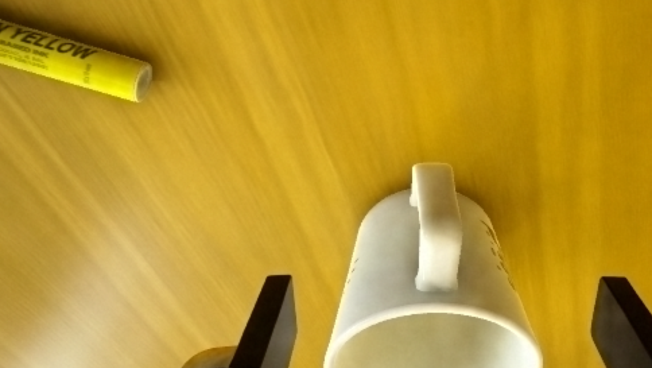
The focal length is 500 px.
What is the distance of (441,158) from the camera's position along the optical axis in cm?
25.3

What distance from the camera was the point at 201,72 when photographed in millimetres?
239

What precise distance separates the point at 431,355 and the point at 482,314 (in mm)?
90

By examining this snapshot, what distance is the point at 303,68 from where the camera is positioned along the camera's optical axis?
0.757 ft

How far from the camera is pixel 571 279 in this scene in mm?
299

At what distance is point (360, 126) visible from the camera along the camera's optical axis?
24.7 cm

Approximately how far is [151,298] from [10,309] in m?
0.10

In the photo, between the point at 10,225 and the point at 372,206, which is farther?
the point at 10,225

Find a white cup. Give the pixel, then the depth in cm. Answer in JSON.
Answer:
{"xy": [433, 258], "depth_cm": 18.4}

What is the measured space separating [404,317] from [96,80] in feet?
0.64

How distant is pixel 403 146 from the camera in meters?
0.25

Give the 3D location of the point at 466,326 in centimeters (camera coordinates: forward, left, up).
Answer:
(26.8, -7.8, -7.9)

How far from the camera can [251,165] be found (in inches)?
10.65

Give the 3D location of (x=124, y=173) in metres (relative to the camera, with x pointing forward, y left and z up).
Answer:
(0.284, 0.105, 0.006)

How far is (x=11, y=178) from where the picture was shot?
296 mm

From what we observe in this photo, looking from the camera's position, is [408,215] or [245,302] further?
[245,302]

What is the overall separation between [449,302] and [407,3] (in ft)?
0.41

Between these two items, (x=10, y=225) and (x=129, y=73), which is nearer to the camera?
(x=129, y=73)
